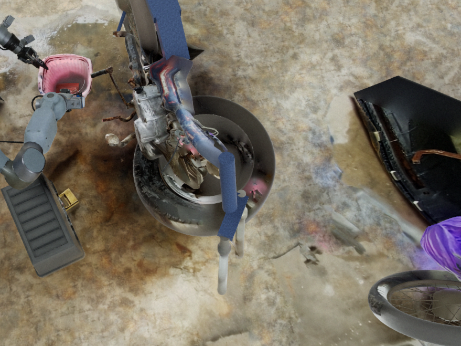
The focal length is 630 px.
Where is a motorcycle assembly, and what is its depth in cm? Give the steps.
Location: (151, 104)
Edge pixels: (135, 135), (191, 67)
Size in the image = sqrt((191 - 135)^2 + (135 - 67)^2) = 88 px
Real size: about 32.0 cm
Distance from the camera = focal length * real size / size in the image = 630 * 32.0 / 88 = 229.1 cm
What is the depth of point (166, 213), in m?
2.38
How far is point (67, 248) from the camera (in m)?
2.32
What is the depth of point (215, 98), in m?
2.53
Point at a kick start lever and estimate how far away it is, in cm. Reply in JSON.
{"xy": [96, 73], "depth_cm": 232.7}
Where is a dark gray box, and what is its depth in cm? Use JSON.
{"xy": [42, 212], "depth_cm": 235.5}
